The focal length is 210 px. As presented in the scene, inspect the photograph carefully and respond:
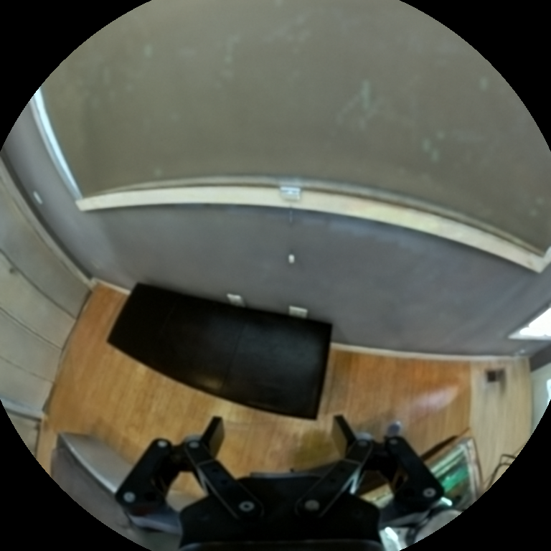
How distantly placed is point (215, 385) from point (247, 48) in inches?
40.59

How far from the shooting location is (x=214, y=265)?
0.813 m

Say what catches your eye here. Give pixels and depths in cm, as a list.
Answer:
- dark bench (155, 335): 88.3 cm

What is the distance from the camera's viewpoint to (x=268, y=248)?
0.650m

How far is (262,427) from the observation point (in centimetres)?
97.2

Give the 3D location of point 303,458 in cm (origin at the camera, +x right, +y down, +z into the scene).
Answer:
(15.5, 102.4, 84.4)

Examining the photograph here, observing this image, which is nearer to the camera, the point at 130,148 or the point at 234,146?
the point at 234,146

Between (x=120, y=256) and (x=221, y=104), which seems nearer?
(x=221, y=104)

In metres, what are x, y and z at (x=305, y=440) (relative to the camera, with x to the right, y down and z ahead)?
(0.168, 0.930, 0.911)

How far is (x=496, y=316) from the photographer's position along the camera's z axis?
1.877ft

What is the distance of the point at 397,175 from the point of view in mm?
336

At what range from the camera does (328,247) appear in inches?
22.90

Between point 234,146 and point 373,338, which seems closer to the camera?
point 234,146

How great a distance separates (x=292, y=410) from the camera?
681mm

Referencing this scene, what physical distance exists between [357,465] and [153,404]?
1.508m

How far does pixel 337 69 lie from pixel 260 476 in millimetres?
481

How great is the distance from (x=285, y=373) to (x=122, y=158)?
96.0 cm

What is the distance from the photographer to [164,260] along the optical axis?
2.926ft
